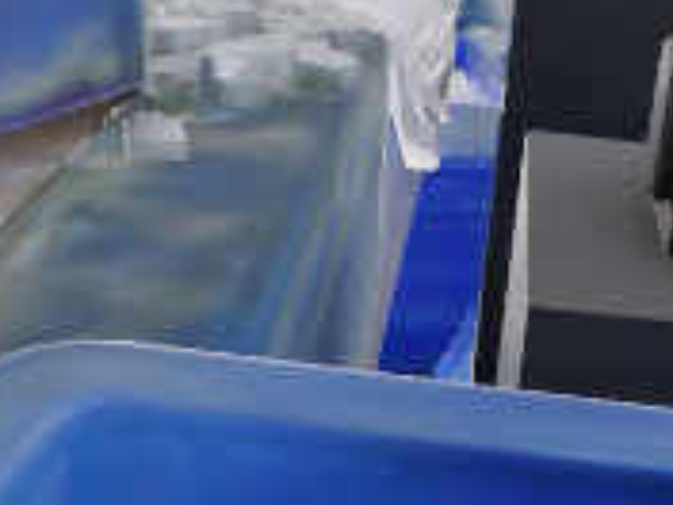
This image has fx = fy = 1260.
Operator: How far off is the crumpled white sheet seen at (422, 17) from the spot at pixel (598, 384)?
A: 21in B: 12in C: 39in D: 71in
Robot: B
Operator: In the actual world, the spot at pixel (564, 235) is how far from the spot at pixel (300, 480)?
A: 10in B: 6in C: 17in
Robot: B
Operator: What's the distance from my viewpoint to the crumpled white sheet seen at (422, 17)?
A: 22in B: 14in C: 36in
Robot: A
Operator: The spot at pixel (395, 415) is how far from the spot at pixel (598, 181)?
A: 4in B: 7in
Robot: B
